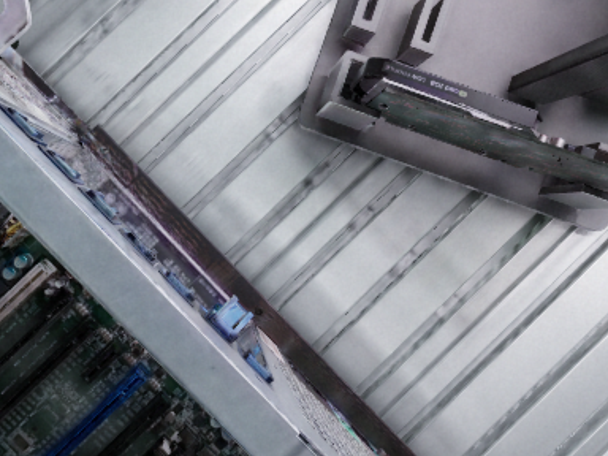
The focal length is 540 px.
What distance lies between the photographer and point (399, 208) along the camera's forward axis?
0.35 m

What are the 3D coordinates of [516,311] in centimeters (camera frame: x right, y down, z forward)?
(13.5, 5.3, 37.0)

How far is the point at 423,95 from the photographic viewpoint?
0.27 metres

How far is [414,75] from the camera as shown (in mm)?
268

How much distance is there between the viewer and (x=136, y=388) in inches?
11.70

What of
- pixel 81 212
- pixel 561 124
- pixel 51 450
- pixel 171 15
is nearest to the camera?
pixel 81 212

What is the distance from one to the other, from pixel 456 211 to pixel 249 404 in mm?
247

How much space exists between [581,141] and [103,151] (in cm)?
29.7

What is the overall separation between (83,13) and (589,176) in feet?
1.00

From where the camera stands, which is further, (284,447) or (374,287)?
(374,287)

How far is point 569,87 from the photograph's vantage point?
0.33m

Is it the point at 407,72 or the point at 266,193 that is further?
the point at 266,193

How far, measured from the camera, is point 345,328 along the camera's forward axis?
0.36 m

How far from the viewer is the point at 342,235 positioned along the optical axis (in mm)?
362

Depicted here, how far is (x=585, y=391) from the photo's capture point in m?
0.38

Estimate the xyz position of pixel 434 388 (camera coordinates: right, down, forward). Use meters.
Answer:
(0.082, 0.103, 0.362)

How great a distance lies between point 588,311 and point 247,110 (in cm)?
25.5
